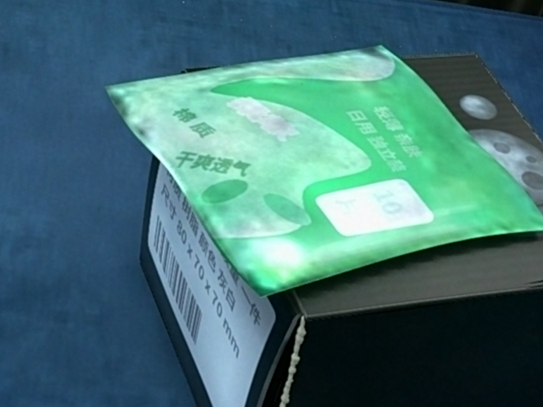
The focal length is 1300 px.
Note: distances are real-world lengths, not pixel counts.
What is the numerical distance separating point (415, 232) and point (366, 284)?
2.0 centimetres

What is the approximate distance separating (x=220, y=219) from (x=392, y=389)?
7.0cm

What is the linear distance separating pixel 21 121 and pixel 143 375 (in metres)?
0.123

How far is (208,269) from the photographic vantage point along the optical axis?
1.215 ft

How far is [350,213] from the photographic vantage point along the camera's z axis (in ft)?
1.102

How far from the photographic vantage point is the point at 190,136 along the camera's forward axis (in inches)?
13.72

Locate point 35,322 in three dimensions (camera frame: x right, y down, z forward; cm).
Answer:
(-7.5, 3.8, 40.9)

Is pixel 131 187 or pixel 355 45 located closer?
pixel 131 187

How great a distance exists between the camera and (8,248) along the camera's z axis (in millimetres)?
429

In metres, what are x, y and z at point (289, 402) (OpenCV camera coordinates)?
(0.005, 0.052, 0.343)

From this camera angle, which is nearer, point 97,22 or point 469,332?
point 469,332

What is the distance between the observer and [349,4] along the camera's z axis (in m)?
0.584

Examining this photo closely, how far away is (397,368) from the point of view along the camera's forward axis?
0.348 meters

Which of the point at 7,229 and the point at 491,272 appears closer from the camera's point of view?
the point at 491,272

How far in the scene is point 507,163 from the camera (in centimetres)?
38.3

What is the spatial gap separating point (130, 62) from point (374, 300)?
222mm

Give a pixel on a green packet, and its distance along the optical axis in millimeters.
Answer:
(328, 197), 339 millimeters

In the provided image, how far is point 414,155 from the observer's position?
359mm
